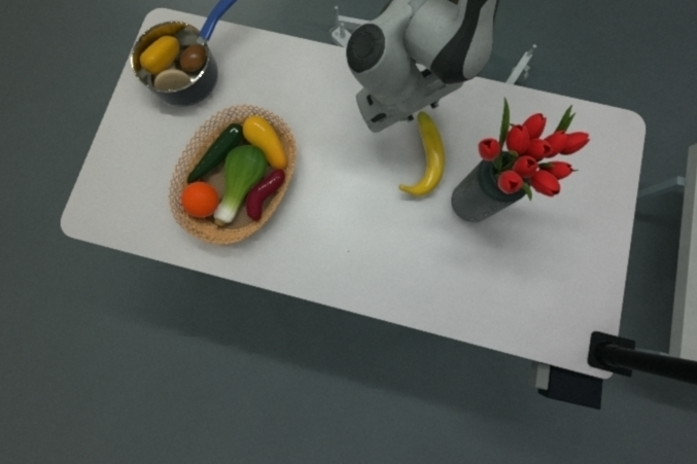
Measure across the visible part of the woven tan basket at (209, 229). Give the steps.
Actual size ≈ 22.8 cm
Endpoints: (186, 147), (279, 201)
Size in the image = √((279 − 186)² + (201 − 147)²) = 108 px
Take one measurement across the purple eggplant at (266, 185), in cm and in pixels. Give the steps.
Actual size ≈ 12.0 cm
Endpoints: (247, 215), (278, 168)
Size in the image = √((278 − 247)² + (215 − 168)²) = 56 px
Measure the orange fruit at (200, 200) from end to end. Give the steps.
Actual size ≈ 7.1 cm
Endpoints: (200, 182), (200, 217)
Size in the image = 217 − 182 = 35 px
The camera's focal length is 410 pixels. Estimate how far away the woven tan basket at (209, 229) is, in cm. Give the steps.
Depth = focal length × actual size / size in the image = 410 × 22.8 / 108 = 86.6 cm
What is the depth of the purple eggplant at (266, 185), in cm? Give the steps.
Depth = focal length × actual size / size in the image = 410 × 12.0 / 56 = 87.9 cm
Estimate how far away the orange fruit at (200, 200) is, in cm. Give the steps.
Depth = focal length × actual size / size in the image = 410 × 7.1 / 35 = 83.2 cm
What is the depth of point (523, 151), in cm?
61.6
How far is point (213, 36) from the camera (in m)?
0.989
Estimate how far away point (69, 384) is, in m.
1.545
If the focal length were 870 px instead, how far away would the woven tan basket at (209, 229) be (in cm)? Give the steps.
Depth = focal length × actual size / size in the image = 870 × 22.8 / 108 = 183.7 cm
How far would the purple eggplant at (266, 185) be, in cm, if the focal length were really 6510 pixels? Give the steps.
Depth = focal length × actual size / size in the image = 6510 × 12.0 / 56 = 1395.0 cm
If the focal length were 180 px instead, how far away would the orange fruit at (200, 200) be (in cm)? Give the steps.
Depth = focal length × actual size / size in the image = 180 × 7.1 / 35 = 36.5 cm
